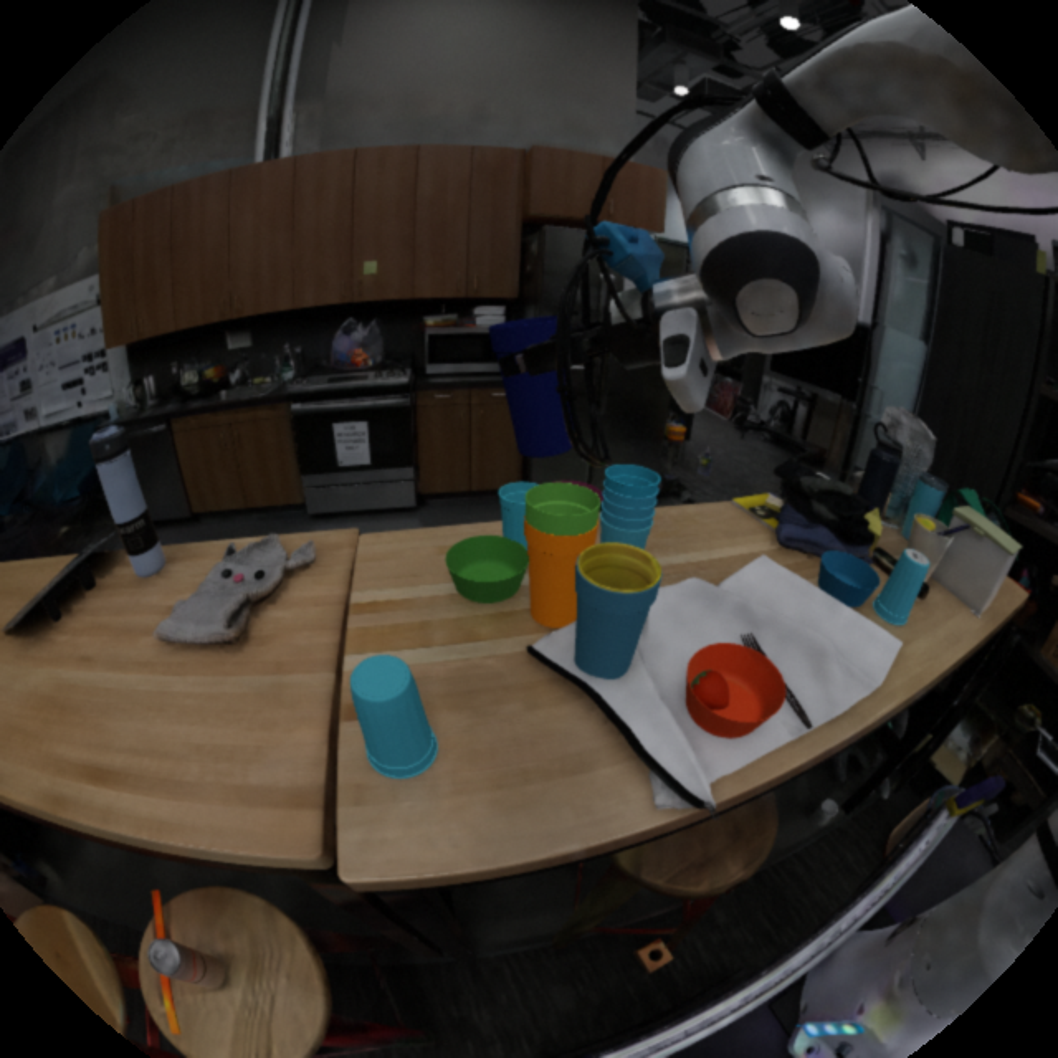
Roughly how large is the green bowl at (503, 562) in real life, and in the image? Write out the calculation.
Real size ≈ 11.4 cm
Edge pixels: (448, 569), (525, 569)
Size in the image = 525 - 448 = 77 px
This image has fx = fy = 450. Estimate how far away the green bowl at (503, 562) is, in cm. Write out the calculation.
Depth = focal length * real size / size in the image = 450 * 11.4 / 77 = 66.6 cm
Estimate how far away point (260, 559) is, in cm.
66.5
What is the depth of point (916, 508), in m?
0.779
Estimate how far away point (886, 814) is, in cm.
107.6
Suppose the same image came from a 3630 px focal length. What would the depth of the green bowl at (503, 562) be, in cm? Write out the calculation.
Depth = focal length * real size / size in the image = 3630 * 11.4 / 77 = 537.4 cm
